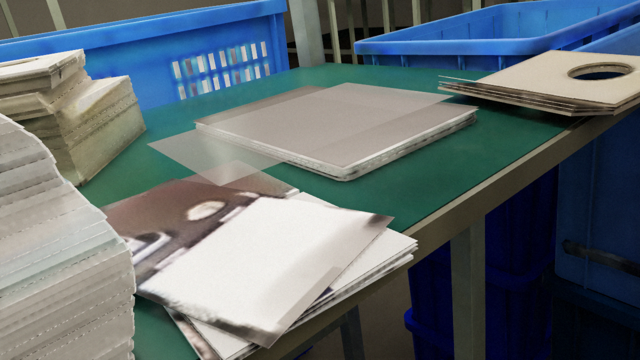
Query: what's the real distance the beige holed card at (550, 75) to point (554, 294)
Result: About 32.8 cm apart.
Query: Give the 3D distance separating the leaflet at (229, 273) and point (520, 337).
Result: Straight line: 73.0 cm.
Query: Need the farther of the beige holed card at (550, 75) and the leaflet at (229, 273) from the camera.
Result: Looks like the beige holed card.
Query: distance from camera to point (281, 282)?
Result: About 22.5 cm from the camera.
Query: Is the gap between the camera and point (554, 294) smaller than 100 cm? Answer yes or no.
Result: yes
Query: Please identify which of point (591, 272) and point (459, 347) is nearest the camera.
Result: Looks like point (591, 272).
